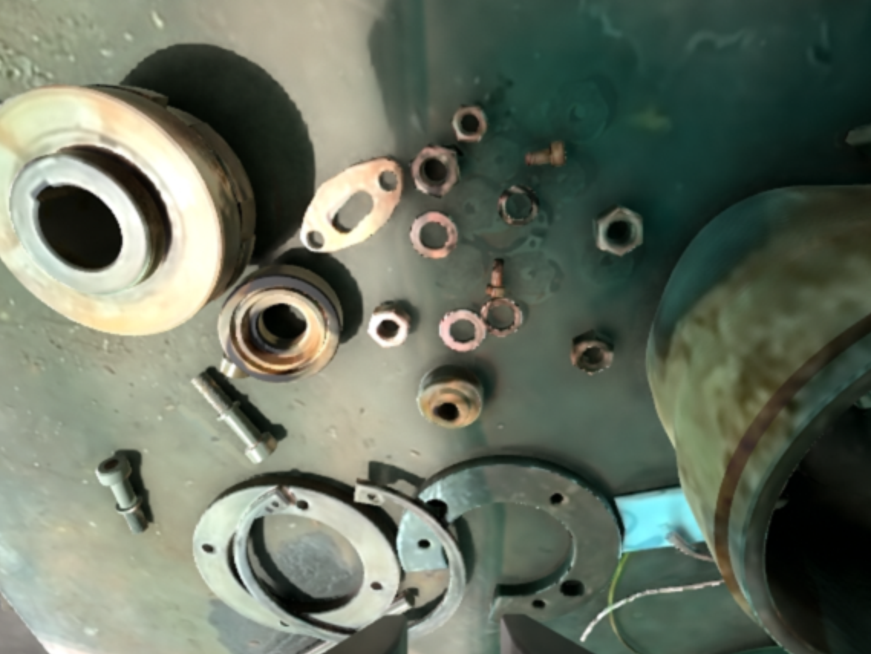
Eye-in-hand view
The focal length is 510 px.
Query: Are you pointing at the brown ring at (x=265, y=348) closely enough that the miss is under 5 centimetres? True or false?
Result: False.
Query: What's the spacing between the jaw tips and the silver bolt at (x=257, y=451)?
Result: 10.6 centimetres in a straight line.
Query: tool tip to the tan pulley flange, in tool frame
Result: That's 7.6 centimetres to the left, 8.2 centimetres up and 2.1 centimetres forward.
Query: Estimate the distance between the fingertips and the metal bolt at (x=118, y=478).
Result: approx 15.2 centimetres
